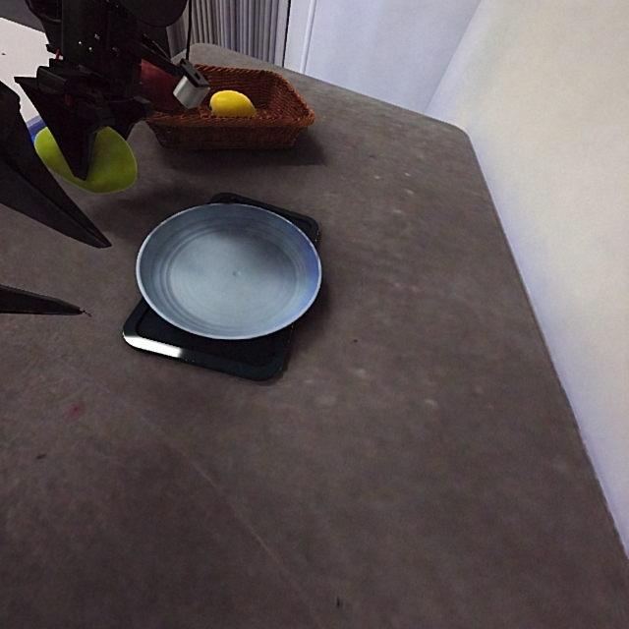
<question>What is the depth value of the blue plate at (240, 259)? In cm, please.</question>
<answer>34.6 centimeters.</answer>
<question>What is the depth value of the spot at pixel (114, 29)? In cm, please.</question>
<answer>23.8 centimeters.</answer>
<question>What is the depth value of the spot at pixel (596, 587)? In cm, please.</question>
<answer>25.0 centimeters.</answer>
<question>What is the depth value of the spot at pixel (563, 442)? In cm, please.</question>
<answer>32.2 centimeters.</answer>
